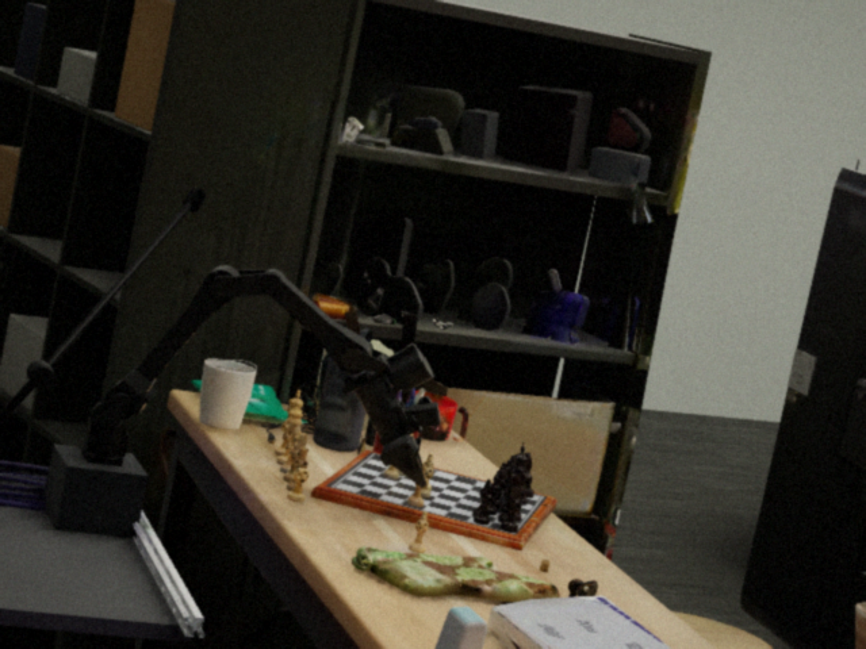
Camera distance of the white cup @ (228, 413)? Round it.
I'd say 4.4 m.
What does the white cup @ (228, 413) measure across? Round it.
That'd be about 0.1 m.
